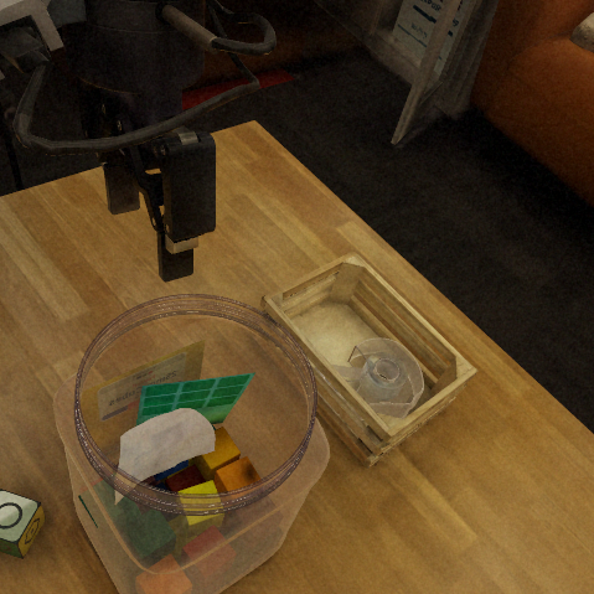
What's the as-the-crow-flies distance from the surface at (0,63) to the clear plastic jar at (259,373)? Use a full sentence.
=> Taking depth into account, the surface at (0,63) and the clear plastic jar at (259,373) are 210 mm apart.
The surface at (168,55) further away than the surface at (365,128)? Answer yes or no.
=> no
camera to the wooden box at (324,341) distance pls
Use a full sentence.
=> The scene depth at the wooden box at (324,341) is 577 mm.
Need to know how much deeper the surface at (315,120) is than the surface at (428,328). Use a full sentence.
=> Subtracting the depth of the surface at (428,328) from that of the surface at (315,120) gives 1561 mm.
the depth at the clear plastic jar at (259,373)? Use a full sentence.
=> In camera coordinates, the clear plastic jar at (259,373) has a depth of 384 mm.
Looking at this photo, would you say the surface at (551,404) is nearer to the camera than the cube at (13,516)? Answer yes or no.
=> no
what is distance of the surface at (0,63) to the camera
Use a full sentence.
=> In camera coordinates, the surface at (0,63) has a depth of 258 mm.
